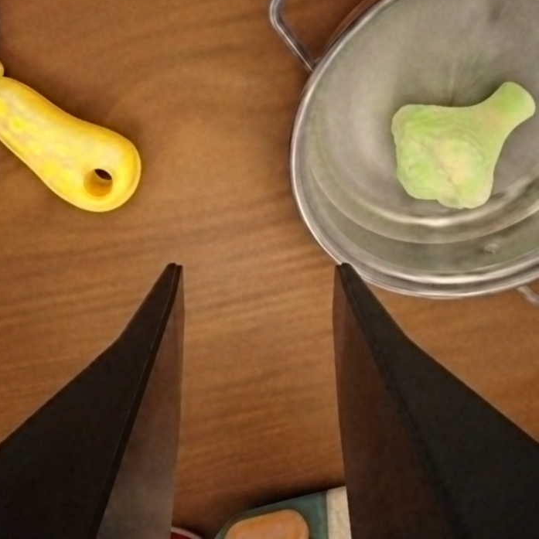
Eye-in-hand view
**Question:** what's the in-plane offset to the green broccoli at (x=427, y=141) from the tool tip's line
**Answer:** 4.6 cm right, 1.5 cm up

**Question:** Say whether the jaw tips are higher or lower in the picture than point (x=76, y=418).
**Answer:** higher

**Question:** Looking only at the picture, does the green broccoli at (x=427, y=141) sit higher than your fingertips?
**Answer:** yes

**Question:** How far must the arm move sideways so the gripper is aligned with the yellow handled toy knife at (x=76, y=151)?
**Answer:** 5.1 cm left

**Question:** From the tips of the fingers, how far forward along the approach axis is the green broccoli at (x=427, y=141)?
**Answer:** 5.8 cm

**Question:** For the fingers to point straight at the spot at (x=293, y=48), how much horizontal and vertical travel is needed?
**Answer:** 1.0 cm right, 3.9 cm up

